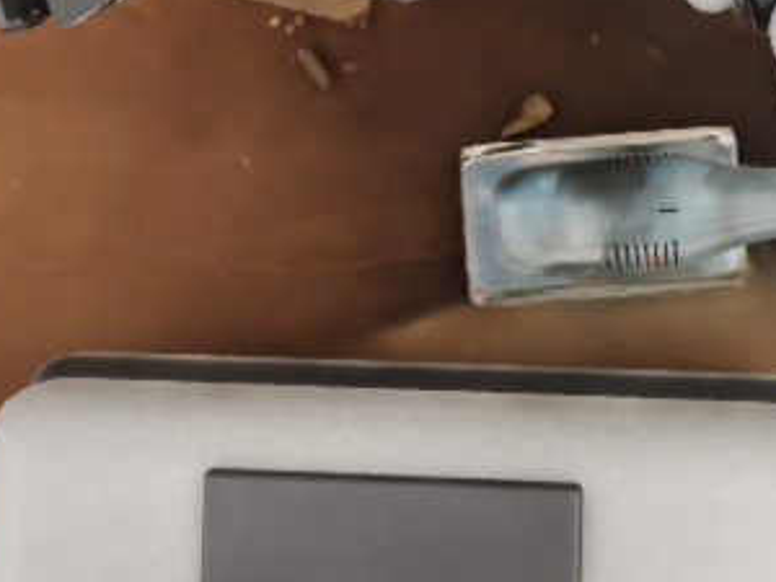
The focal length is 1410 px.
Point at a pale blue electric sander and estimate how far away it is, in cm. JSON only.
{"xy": [712, 208], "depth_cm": 78.7}
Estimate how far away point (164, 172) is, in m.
0.952
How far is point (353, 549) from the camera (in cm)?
72.9
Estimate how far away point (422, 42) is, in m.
0.942
